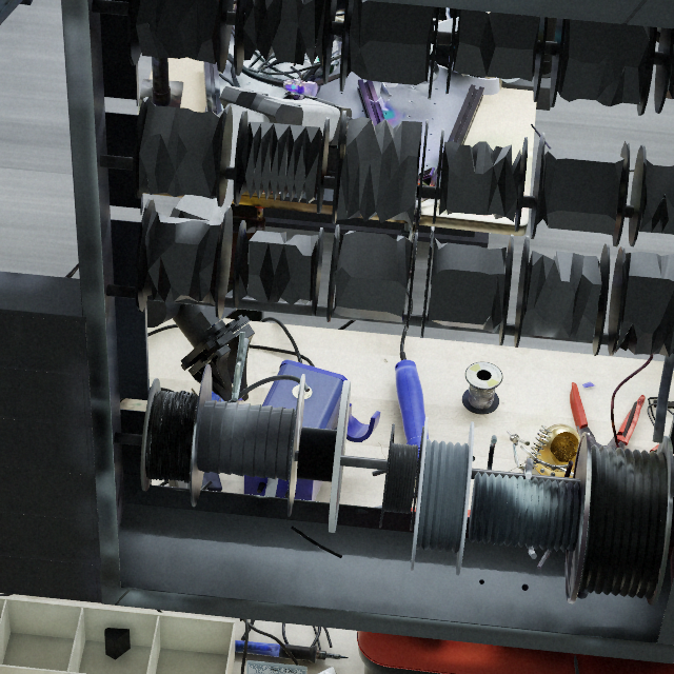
Give me the depth of the blue handled soldering iron seen at <310, 655>.
The blue handled soldering iron seen at <310, 655> sits about 2.68 m away.
Please estimate how far the soldering iron spring stand seen at <561, 468> lies from the crimping pliers seen at <638, 404>.
They're about 0.23 m apart.
Distance of the solder wire spool seen at <486, 397> from the lens?
Looks like 3.00 m.
How far away from the viewer does the crimping pliers seen at <638, 404> sit?
About 3.01 m from the camera.
